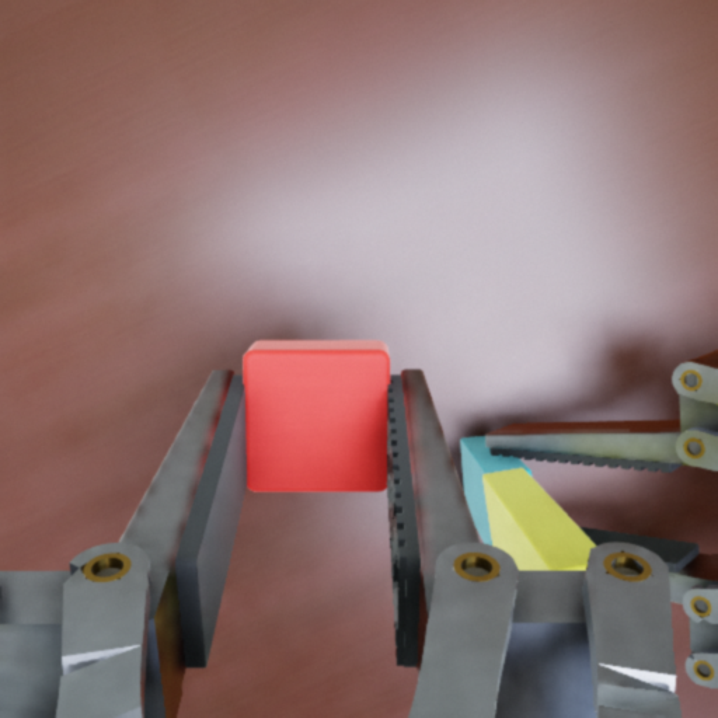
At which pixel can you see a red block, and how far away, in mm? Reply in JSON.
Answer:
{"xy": [320, 432], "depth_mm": 175}

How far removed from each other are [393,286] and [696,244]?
114 mm

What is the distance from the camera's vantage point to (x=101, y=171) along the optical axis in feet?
1.047

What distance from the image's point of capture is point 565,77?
0.315 meters

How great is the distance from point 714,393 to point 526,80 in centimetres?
14.0

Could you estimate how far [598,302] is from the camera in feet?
1.063

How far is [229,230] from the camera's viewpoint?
0.321 meters

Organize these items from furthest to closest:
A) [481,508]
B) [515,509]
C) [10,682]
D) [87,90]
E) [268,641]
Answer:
[268,641]
[87,90]
[481,508]
[515,509]
[10,682]

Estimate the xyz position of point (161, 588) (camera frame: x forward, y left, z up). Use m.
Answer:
(0.114, 0.026, -0.030)

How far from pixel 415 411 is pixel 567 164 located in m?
0.189

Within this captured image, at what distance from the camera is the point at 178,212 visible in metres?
0.321

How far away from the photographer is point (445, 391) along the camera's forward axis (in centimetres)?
32.8

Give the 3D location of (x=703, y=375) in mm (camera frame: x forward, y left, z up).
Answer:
(239, -95, -4)

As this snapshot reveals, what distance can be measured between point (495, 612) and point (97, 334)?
25.3 cm

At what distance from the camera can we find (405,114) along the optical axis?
0.317 metres

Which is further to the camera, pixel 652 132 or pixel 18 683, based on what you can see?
pixel 652 132

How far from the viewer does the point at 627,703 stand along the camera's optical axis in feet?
0.300

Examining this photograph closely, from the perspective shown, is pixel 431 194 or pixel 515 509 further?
pixel 431 194
